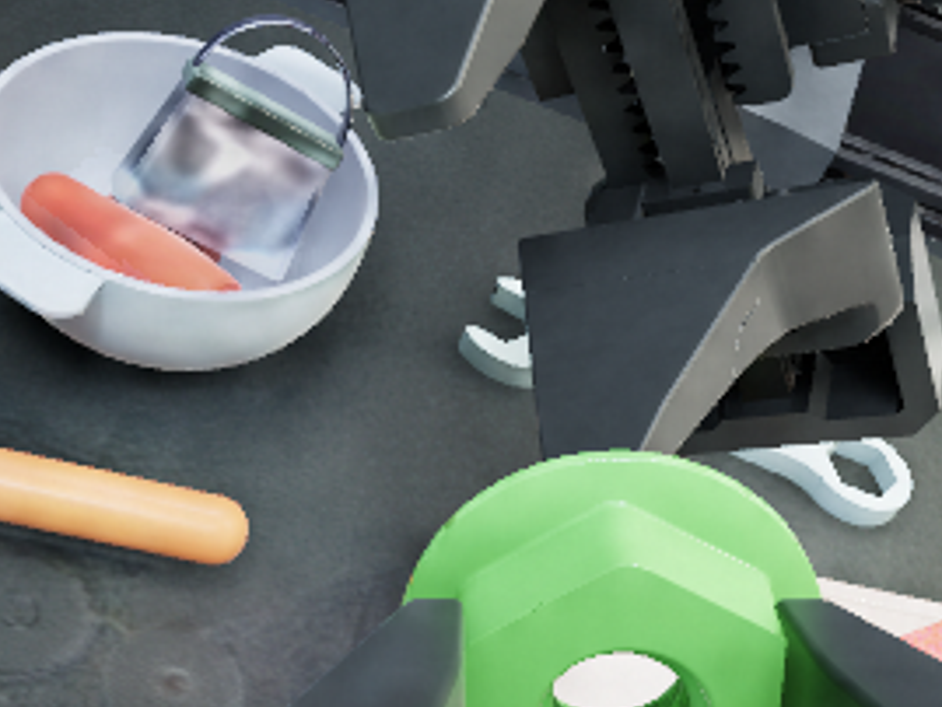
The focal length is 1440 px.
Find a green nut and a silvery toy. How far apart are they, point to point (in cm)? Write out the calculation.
Green nut: pixel (660, 568), depth ≈ 10.1 cm
Silvery toy: pixel (257, 187), depth ≈ 44.7 cm
Offset across the image ≈ 12.3 cm
Depth offset = 44.7 − 10.1 = 34.6 cm
Distance = √(offset across the image² + depth offset²) = √(12.3² + 34.6²) = 36.7 cm
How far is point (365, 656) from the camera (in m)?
0.094
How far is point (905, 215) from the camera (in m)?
0.243
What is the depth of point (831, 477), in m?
0.491
